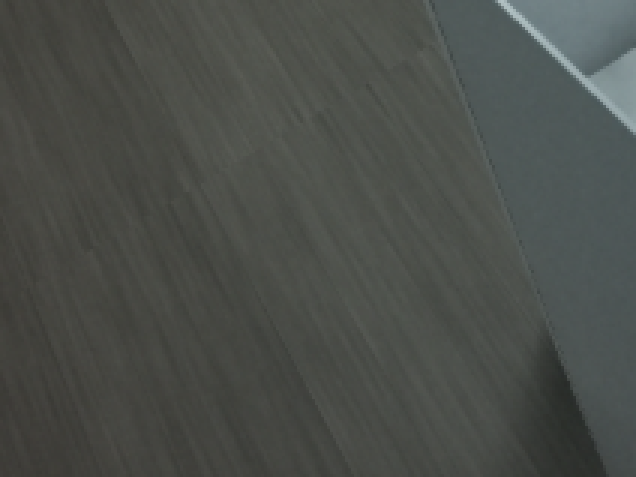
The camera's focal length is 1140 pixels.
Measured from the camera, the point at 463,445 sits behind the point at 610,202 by 1.6m.
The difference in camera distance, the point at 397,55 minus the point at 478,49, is 2.1m.
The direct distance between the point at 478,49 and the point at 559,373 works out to 1.7m.
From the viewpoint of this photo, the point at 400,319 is 2.7m away.
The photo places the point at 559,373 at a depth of 2.5m.
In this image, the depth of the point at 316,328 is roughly 2.8m.
